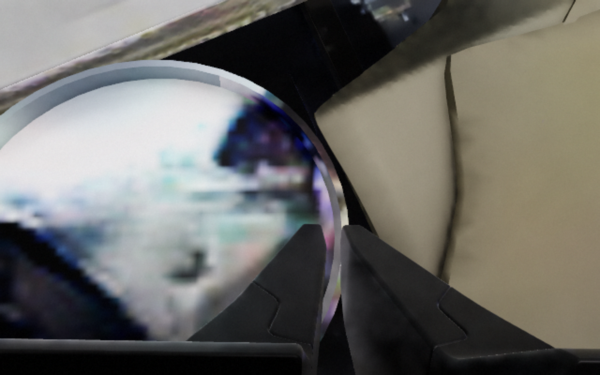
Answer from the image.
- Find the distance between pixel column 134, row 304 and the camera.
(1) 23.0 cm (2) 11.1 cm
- (2)
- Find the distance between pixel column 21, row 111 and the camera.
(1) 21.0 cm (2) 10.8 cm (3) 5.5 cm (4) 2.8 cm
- (2)
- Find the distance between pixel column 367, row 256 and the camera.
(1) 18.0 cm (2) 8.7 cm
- (2)
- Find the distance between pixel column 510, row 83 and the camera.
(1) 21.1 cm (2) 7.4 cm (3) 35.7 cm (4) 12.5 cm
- (3)
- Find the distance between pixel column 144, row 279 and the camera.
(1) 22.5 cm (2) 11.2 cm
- (2)
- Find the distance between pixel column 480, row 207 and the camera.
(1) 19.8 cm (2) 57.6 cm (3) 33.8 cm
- (3)
